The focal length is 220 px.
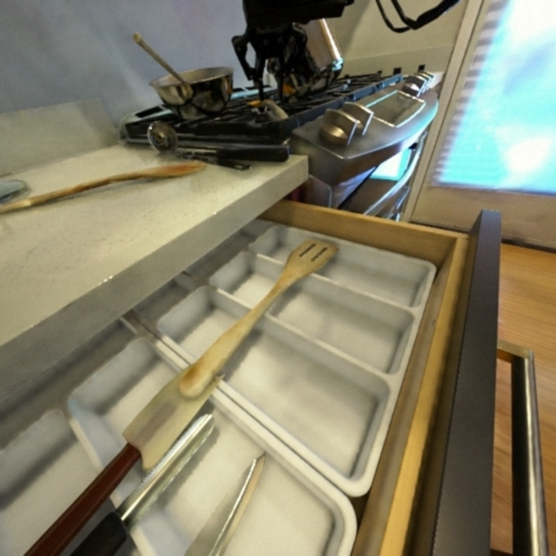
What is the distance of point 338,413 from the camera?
22.6 cm

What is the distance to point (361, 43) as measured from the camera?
4.175 feet

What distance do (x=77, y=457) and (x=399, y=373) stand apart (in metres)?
0.331

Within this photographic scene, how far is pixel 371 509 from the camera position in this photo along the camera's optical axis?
0.158 metres

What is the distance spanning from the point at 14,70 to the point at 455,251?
3.009 ft

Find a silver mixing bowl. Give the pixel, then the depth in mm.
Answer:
[205,100], 476 mm

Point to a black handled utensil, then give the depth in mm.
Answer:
(116,532), 143 mm

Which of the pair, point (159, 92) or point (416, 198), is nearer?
point (159, 92)

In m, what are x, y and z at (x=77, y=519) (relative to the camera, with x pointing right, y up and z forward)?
(-0.140, -0.169, 0.154)

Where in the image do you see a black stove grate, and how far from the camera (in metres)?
(351,96), 0.507 metres

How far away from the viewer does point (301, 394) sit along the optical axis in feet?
0.798

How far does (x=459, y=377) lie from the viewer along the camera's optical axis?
0.449ft

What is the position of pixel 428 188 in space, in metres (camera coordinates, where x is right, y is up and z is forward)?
(1.032, 0.615, 1.512)

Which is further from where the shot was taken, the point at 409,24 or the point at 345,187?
the point at 345,187

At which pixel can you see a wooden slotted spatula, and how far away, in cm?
[304, 265], 32.1 cm

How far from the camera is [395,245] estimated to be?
1.077 ft

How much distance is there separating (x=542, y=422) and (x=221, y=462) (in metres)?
1.199

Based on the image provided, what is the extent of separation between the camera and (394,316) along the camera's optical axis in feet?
0.890

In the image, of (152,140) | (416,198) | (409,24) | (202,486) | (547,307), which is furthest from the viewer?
(416,198)

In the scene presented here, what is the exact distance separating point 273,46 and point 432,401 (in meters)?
0.573

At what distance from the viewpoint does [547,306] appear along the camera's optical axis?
1.099 m
